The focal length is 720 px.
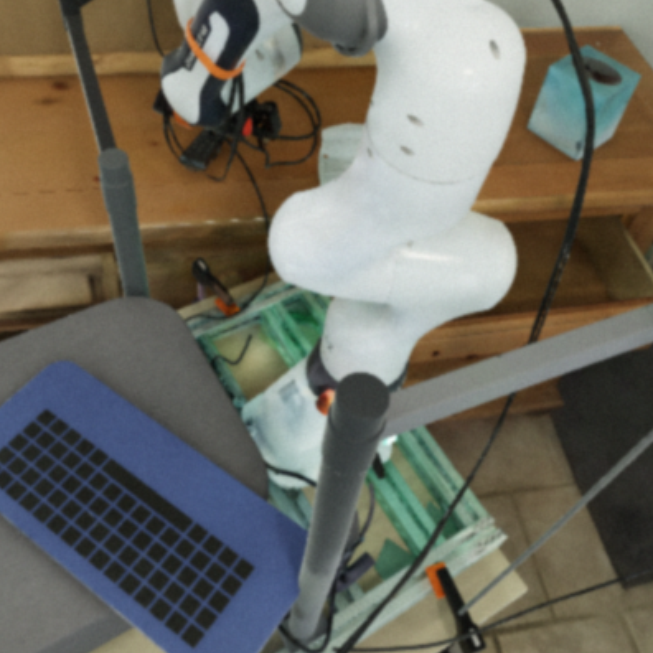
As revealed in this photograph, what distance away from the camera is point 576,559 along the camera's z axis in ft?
5.728

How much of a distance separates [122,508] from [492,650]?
1.168m

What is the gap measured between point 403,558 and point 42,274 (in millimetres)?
724

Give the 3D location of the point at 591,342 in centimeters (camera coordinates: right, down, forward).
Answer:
(17.6, 1.0, 48.3)

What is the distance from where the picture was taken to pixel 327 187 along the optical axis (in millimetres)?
688

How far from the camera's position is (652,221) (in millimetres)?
1378

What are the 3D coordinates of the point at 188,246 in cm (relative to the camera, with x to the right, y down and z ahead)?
(-23.2, -13.5, 119.2)

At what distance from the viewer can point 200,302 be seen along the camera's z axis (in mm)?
1155

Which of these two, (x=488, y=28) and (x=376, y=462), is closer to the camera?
(x=488, y=28)

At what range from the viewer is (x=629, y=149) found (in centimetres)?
128.6

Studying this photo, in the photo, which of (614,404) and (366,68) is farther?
(614,404)

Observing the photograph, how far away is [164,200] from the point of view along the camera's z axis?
1.101 m

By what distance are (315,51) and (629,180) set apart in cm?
60.5

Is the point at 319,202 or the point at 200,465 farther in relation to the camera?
the point at 200,465

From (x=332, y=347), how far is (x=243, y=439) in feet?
0.484

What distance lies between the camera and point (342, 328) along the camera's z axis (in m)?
0.817

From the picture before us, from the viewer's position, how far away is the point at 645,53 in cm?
162.7
